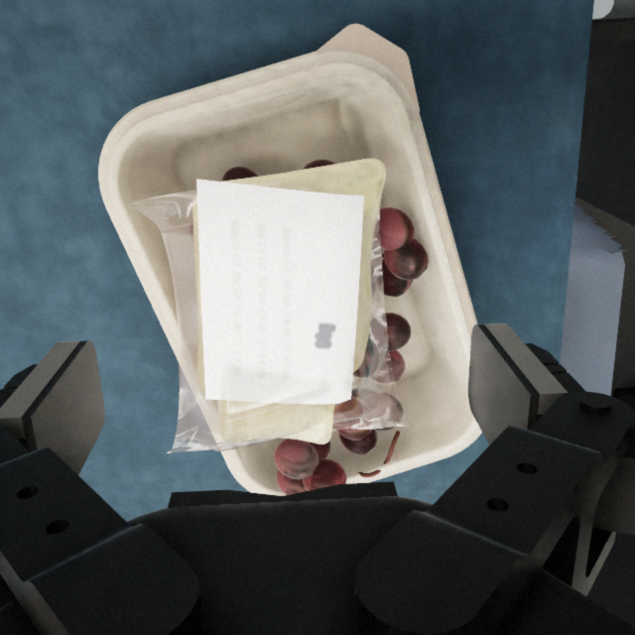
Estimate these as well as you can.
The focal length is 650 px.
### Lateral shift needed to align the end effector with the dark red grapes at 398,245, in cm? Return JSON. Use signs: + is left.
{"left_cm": -4.5}

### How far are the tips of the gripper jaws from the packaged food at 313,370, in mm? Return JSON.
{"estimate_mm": 79}

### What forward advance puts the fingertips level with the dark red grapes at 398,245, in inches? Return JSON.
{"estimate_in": 4.4}

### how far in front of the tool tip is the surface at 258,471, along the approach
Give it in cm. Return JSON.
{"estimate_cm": 11.7}

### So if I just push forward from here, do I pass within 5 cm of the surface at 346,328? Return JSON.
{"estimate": true}

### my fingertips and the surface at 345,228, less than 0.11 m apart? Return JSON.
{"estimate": true}

